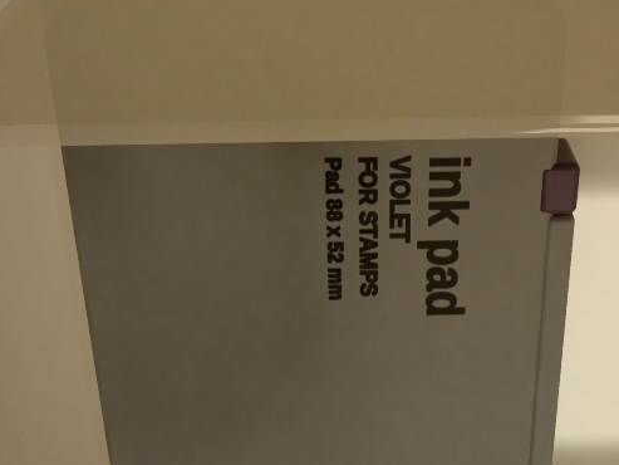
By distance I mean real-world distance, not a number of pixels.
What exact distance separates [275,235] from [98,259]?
2.3 centimetres

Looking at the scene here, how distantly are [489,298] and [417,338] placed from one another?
11 millimetres

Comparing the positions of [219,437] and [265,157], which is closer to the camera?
[265,157]

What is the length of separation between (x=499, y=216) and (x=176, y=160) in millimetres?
41

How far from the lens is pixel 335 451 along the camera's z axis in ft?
0.520

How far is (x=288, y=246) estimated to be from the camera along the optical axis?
14.2 centimetres

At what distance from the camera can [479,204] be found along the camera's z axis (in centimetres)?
13.9

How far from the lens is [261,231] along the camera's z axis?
14.1 cm

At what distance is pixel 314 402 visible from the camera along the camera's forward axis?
0.154 meters

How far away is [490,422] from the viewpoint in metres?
0.155

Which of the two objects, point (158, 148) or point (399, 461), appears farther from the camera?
point (399, 461)

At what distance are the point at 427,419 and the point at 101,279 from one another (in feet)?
0.161

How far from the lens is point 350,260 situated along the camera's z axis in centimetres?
14.3

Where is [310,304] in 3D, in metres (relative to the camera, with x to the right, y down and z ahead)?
(0.000, 0.010, 0.146)

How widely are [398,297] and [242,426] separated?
0.100 ft

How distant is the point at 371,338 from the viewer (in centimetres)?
14.9

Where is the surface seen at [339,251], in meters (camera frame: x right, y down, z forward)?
(0.004, 0.002, 0.142)

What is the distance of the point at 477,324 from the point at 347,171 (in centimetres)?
2.9

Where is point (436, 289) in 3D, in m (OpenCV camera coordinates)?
(0.017, 0.007, 0.145)

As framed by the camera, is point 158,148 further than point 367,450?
No

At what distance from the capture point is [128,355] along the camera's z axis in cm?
15.1
